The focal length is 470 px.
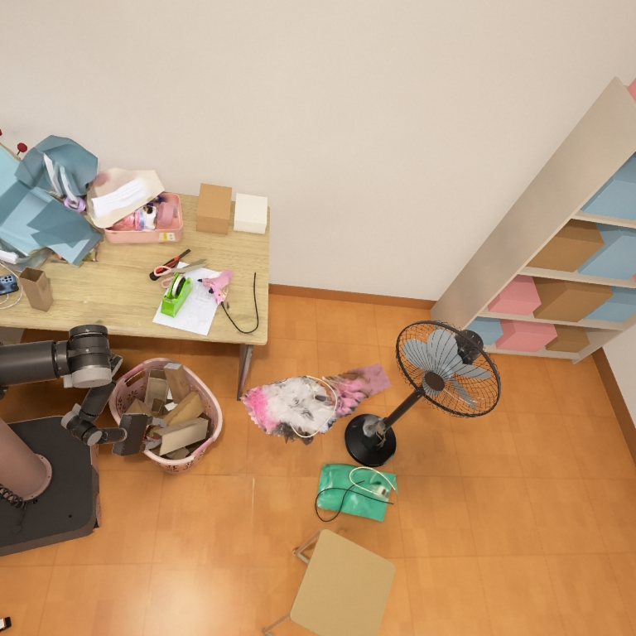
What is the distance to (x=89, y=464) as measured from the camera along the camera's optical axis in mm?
1995

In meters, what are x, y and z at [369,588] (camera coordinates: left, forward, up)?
(-0.200, 1.805, -1.043)

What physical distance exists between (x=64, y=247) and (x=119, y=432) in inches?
29.87

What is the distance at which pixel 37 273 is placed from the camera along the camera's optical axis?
1667 mm

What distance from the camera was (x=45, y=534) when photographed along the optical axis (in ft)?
6.00

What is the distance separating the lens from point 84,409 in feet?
4.87

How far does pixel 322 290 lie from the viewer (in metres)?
2.98

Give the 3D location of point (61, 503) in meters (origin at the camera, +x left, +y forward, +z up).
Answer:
(1.038, 1.896, -0.753)

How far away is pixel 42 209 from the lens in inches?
73.18

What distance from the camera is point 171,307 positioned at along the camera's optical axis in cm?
183.7

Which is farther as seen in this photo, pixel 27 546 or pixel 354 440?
pixel 354 440

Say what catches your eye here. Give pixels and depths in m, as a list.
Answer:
- brown box (214,223): 2.096 m
- green plastic bag (336,493): 2.393 m
- standing fan (368,451): 2.538 m
- stool (352,586): 1.794 m

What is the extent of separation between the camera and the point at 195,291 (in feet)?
6.45

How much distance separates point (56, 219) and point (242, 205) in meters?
0.77

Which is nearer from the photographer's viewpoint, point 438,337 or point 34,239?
point 438,337

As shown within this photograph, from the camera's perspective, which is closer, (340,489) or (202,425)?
(202,425)

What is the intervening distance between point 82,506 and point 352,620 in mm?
1157

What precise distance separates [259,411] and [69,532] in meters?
0.95
